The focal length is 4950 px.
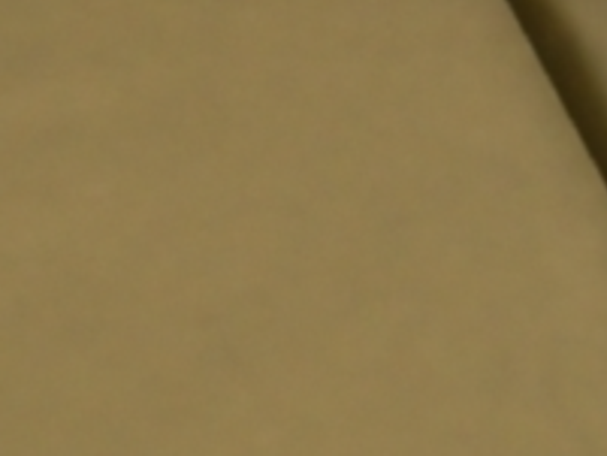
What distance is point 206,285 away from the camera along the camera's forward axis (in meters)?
0.31

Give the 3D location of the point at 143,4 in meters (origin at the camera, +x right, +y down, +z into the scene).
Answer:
(-0.011, -0.015, 0.330)

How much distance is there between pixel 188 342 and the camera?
306 millimetres

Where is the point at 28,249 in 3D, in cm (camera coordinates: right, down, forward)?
(-1.7, 0.1, 31.1)

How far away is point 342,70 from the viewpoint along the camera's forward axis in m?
0.33

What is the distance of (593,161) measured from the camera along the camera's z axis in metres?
0.33

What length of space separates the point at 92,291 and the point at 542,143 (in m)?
0.03

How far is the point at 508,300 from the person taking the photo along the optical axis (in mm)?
310

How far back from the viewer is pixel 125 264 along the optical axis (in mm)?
311

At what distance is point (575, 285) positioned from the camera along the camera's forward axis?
311 mm

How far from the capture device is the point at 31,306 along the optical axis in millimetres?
308

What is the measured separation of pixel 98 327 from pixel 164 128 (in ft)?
0.06

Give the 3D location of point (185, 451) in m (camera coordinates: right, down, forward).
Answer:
(-0.007, 0.013, 0.299)

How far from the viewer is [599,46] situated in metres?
0.33
